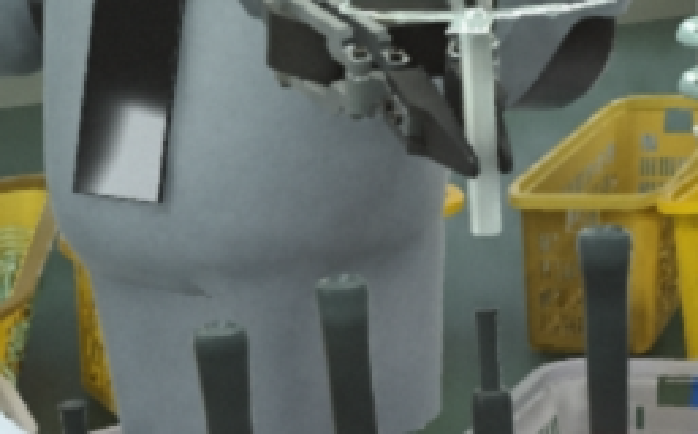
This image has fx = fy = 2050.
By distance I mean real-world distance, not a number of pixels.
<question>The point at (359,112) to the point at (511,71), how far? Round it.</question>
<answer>Approximately 36 centimeters</answer>
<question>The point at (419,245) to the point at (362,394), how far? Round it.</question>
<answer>Approximately 61 centimeters</answer>
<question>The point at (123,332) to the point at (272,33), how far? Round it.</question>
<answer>Approximately 56 centimeters</answer>
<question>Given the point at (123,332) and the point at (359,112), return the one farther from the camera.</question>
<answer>The point at (123,332)</answer>
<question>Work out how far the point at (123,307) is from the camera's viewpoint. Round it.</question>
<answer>Approximately 130 centimeters</answer>
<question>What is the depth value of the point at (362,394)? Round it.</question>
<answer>Approximately 70 centimeters</answer>
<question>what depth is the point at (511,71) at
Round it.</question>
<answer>Approximately 111 centimeters</answer>
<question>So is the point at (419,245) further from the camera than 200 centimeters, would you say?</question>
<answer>Nope</answer>
